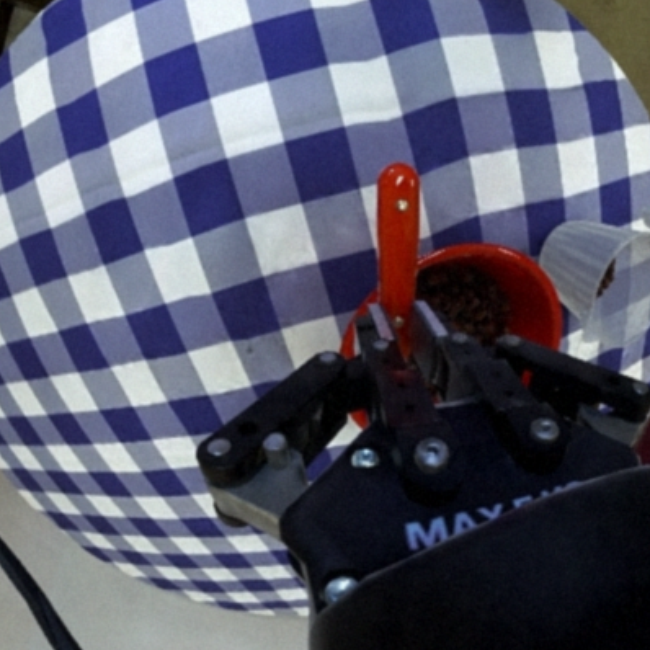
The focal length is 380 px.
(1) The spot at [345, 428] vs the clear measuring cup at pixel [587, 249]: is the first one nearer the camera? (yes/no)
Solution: No.
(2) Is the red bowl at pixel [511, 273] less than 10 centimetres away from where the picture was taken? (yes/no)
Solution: No.
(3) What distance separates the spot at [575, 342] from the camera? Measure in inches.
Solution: 12.2 inches.
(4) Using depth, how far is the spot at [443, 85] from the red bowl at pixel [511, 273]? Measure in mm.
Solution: 138 millimetres.
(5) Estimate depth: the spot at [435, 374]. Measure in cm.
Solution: 14.0 centimetres.
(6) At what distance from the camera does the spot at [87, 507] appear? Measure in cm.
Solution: 40.1 centimetres.
